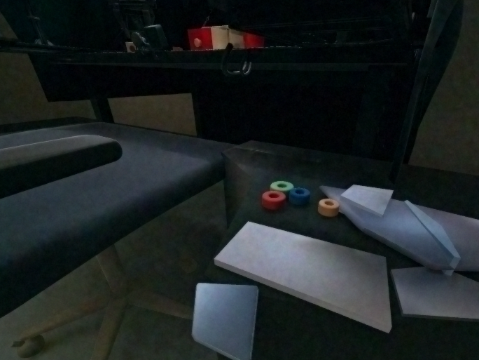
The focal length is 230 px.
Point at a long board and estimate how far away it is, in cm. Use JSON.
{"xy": [331, 276], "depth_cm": 21.5}
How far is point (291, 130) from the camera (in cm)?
135.1
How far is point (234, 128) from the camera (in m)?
1.53
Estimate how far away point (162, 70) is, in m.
1.23
